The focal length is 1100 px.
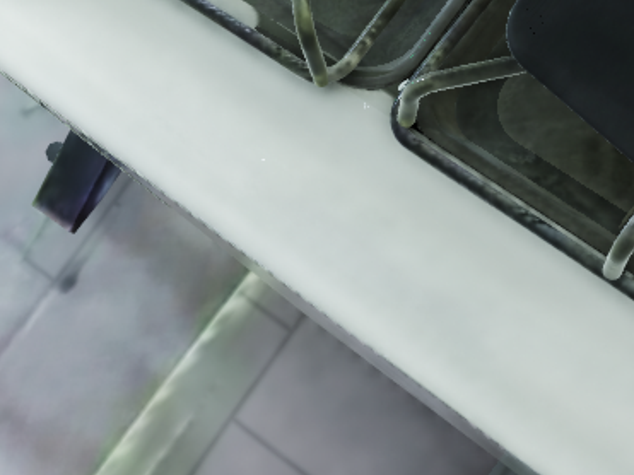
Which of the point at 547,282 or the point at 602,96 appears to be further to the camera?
the point at 547,282

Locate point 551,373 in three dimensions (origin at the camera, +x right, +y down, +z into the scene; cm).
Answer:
(8.6, 5.0, 40.6)

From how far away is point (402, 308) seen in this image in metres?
0.416

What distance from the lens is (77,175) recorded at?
1.351m

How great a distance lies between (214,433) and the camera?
4.483ft

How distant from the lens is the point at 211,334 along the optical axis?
55.03 inches

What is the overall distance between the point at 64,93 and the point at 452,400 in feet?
0.682

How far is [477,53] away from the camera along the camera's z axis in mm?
456

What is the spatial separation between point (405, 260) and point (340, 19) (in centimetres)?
12.3

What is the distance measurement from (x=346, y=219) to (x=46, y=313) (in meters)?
1.082

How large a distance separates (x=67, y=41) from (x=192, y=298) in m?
0.951

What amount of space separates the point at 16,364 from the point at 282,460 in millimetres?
379

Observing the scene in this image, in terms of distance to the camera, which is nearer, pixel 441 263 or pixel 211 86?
pixel 441 263

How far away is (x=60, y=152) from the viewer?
1.359m

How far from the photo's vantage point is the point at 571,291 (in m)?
0.419

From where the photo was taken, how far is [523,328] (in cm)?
41.6

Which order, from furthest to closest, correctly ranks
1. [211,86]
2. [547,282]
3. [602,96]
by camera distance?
[211,86], [547,282], [602,96]

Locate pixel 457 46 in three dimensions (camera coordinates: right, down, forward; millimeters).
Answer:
(58, -78, 451)

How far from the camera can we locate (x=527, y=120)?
45.7cm

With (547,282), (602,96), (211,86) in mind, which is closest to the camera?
(602,96)

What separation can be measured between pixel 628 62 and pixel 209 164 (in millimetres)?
169

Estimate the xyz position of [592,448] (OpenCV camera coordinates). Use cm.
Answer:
(9.7, 7.4, 39.0)

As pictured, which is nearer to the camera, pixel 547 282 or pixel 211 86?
pixel 547 282
